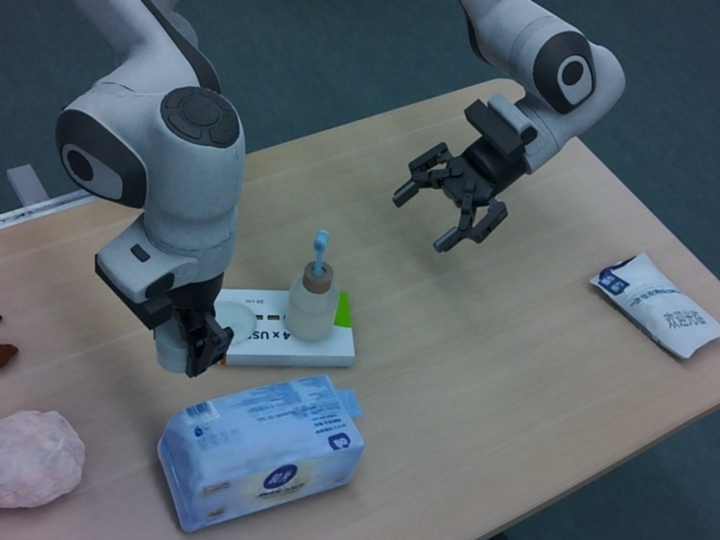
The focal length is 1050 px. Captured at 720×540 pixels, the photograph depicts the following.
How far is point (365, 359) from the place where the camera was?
1.412 meters

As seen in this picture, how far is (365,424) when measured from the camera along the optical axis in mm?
1344

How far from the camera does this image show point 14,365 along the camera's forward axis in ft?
4.325

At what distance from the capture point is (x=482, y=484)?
51.72 inches

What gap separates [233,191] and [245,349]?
45.1 centimetres

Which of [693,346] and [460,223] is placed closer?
[460,223]

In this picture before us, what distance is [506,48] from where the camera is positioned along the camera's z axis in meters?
1.331

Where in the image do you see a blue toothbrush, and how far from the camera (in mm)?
[318,241], 1250 mm

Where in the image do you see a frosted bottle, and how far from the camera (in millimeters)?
(320, 310), 1337 millimeters

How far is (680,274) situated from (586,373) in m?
0.276

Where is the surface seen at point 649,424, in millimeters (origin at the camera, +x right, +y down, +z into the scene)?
(390, 208, 1417)

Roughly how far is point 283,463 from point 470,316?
424 mm

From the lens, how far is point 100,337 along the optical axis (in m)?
1.366

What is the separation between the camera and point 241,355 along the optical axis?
4.446ft

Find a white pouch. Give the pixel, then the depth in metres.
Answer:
[650, 287], 1.537 metres

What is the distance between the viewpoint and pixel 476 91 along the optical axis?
6.018ft

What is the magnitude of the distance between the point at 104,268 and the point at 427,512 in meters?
0.524

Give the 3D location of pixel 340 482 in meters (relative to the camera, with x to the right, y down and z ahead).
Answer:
(-0.023, 0.256, 1.263)

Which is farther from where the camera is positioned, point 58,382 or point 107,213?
point 107,213

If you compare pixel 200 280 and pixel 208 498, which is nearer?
pixel 200 280
